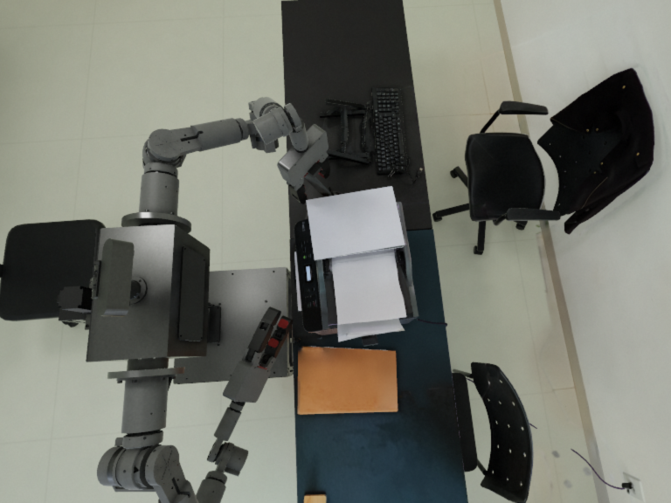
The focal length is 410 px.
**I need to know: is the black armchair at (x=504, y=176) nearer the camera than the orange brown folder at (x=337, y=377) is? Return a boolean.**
False

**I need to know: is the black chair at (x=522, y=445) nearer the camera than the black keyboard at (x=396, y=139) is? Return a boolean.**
True

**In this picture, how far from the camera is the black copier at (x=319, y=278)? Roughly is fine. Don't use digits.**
Four feet.

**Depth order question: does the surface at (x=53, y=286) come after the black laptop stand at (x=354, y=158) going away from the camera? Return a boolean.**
True

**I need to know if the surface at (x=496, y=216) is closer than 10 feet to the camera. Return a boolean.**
True

